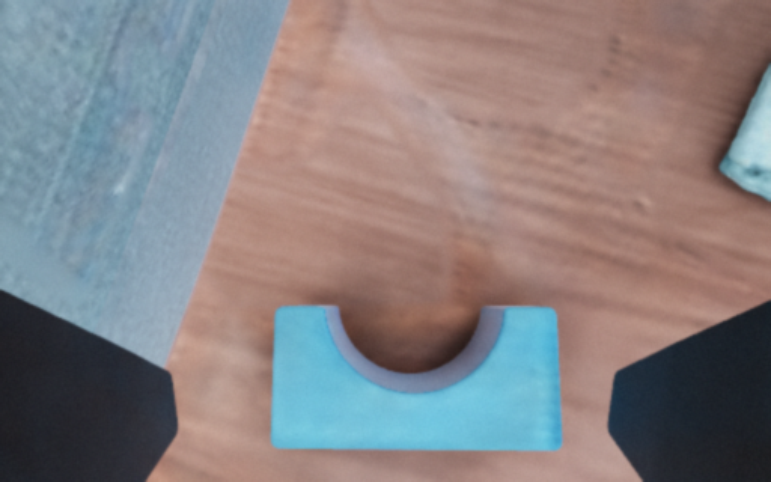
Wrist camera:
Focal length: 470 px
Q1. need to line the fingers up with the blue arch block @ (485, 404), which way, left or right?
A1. right

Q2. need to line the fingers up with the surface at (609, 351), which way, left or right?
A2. right

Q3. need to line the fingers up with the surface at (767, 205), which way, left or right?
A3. right

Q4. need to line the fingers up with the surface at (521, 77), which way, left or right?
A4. right

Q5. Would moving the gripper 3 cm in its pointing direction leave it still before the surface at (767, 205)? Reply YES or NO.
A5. YES

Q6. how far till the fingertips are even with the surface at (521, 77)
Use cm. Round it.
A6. 8

